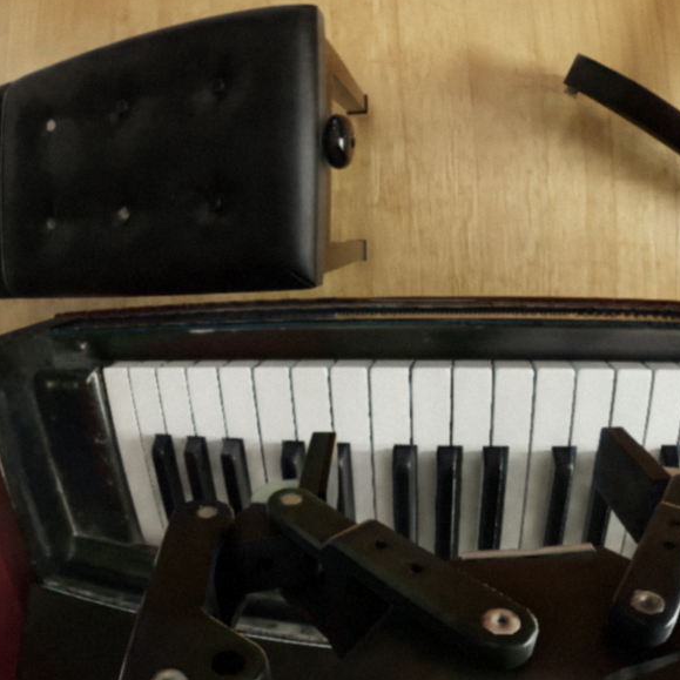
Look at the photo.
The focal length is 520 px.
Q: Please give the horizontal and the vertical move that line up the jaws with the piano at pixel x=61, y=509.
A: Left 283 millimeters; down 139 millimeters
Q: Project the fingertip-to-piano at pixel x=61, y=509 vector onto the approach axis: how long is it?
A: 156 millimeters
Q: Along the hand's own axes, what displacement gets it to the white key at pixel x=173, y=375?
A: Left 159 millimeters; down 23 millimeters; forward 148 millimeters
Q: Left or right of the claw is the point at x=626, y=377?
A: Right
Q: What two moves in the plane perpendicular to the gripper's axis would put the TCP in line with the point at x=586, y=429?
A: Right 95 millimeters; down 43 millimeters
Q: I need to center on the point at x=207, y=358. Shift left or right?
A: Left
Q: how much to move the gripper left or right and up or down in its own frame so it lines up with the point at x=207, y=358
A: Left 139 millimeters; down 17 millimeters
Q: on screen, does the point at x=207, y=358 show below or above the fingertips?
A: Above
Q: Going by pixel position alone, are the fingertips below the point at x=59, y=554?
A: No
